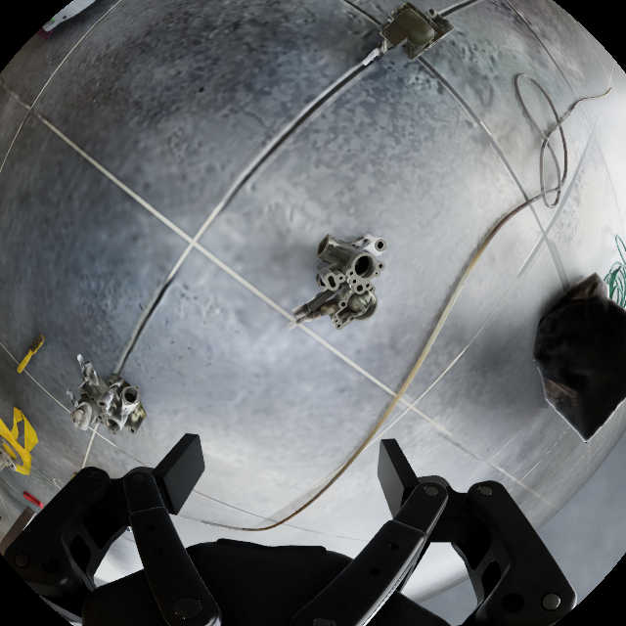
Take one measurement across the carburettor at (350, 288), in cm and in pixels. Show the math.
Actual size ≈ 7.7 cm
Edges: (315, 276), (376, 297)
Size in pixels = √((376 - 315)² + (297 - 276)²) = 65 px
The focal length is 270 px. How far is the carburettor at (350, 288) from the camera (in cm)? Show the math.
Distance from the camera = focal length · actual size / size in pixels = 270 · 7.7 / 65 = 32.0 cm
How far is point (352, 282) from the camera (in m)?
0.272
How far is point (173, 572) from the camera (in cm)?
3.3
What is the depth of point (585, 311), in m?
0.329
